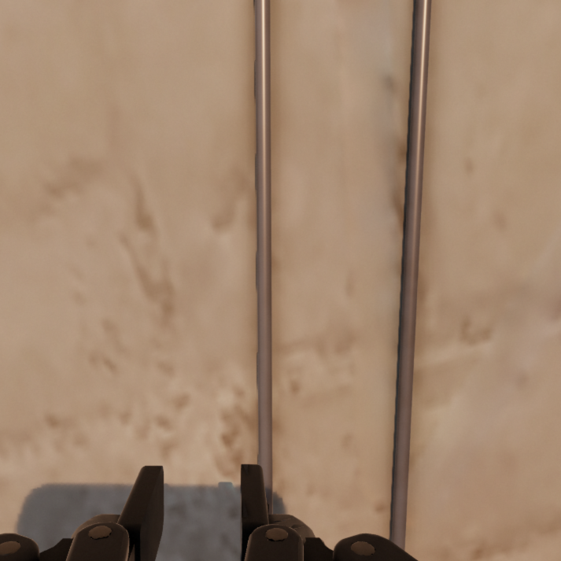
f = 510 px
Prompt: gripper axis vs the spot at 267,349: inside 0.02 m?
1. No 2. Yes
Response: 1

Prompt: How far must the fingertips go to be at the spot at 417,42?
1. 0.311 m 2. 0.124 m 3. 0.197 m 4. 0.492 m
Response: 3

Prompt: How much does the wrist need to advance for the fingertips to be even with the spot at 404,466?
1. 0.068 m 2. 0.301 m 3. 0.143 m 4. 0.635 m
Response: 1

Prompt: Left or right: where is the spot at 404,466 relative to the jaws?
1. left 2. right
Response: 2

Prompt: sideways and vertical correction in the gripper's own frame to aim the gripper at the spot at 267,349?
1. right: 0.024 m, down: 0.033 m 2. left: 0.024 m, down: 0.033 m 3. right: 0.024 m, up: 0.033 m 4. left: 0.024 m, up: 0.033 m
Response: 3

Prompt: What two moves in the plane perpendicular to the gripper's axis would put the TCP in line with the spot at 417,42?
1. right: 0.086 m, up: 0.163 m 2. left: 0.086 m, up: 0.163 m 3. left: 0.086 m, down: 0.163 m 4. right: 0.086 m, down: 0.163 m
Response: 1

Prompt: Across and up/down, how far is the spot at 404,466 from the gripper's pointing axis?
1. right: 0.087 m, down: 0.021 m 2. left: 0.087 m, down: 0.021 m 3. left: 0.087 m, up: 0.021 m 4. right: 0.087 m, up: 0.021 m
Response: 1

